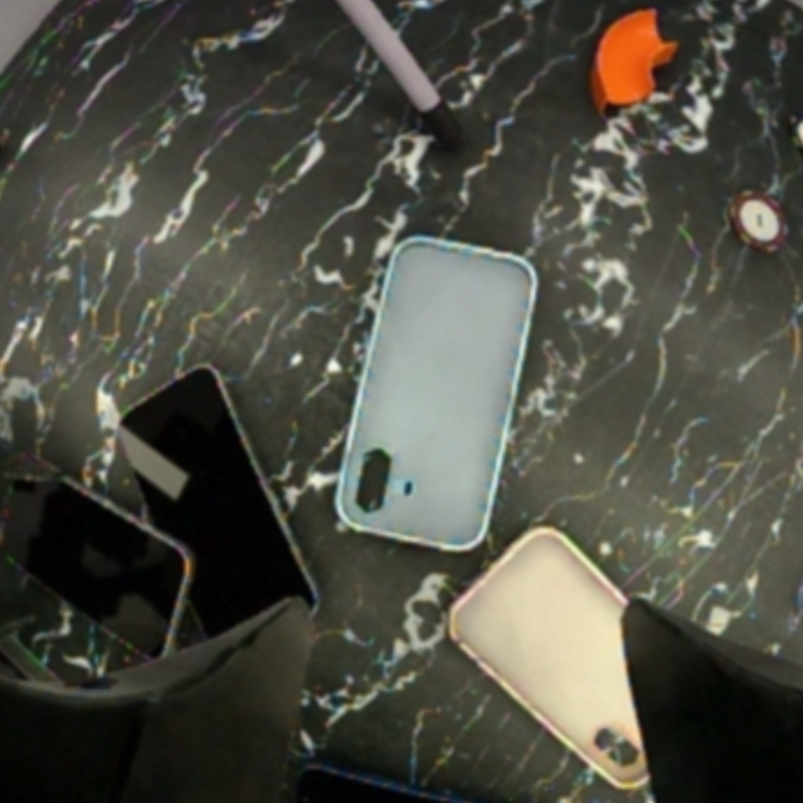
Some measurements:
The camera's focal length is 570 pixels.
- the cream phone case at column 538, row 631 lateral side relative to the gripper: Right
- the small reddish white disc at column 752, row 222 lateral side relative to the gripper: Right
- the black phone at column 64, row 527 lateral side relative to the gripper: Left
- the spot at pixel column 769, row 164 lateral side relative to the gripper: Right
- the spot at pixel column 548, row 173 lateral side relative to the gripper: Right
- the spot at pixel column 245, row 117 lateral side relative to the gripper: Left
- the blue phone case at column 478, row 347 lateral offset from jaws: 0.3 in to the right
